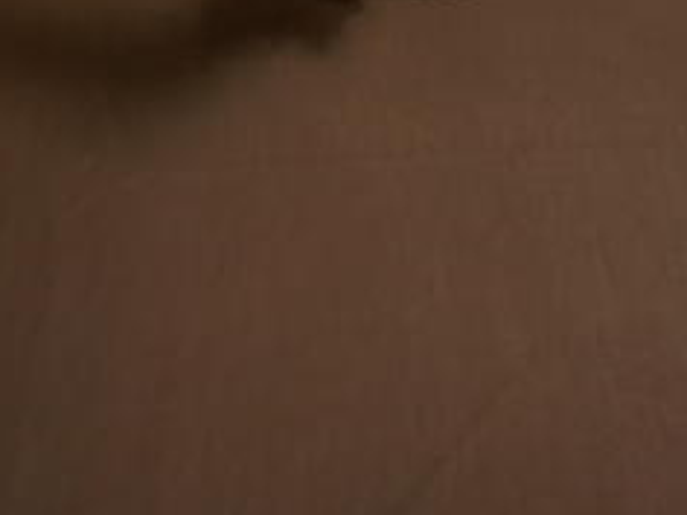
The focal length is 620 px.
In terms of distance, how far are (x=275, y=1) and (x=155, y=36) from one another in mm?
90

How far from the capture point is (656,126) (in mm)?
415

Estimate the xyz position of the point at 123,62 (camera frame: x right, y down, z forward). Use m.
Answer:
(-0.143, -0.135, 0.449)

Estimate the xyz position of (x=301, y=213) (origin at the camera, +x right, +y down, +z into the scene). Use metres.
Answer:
(-0.022, -0.028, 0.385)

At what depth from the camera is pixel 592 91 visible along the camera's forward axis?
433 mm

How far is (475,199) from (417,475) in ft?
0.54

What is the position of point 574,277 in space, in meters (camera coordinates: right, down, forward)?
(0.139, 0.012, 0.357)

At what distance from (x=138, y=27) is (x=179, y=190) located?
151 millimetres

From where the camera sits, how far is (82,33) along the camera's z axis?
464 mm

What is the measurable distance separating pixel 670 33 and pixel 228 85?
36.0cm

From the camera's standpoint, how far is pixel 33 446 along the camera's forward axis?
32.8 centimetres

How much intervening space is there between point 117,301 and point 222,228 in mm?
63

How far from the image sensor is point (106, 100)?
1.418 feet

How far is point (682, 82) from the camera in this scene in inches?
17.21

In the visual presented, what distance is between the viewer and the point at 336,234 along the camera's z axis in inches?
14.86

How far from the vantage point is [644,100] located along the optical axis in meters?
0.43

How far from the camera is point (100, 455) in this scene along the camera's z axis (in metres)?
0.33

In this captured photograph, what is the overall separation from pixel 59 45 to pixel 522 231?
1.102ft
